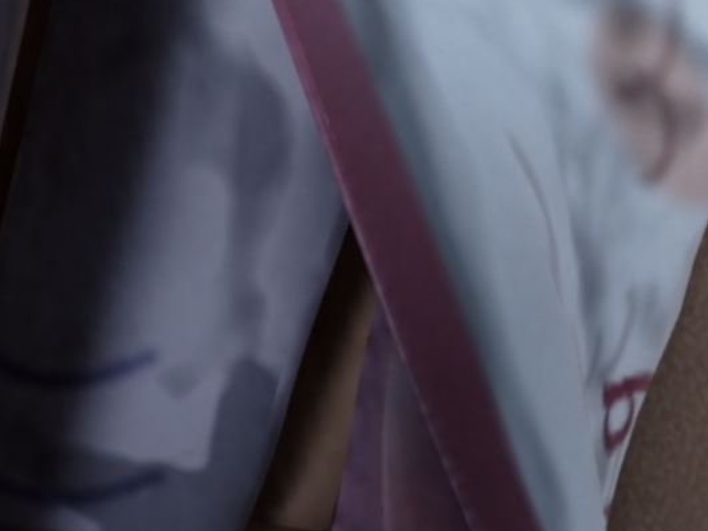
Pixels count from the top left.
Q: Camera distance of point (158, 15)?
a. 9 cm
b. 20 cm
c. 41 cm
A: b.
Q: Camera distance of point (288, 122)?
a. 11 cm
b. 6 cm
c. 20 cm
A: c.
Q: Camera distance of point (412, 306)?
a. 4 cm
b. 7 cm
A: b.
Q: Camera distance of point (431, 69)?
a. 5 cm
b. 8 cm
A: b.
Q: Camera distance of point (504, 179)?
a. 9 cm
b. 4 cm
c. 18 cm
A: a.
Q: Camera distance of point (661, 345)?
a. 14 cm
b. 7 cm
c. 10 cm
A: a.
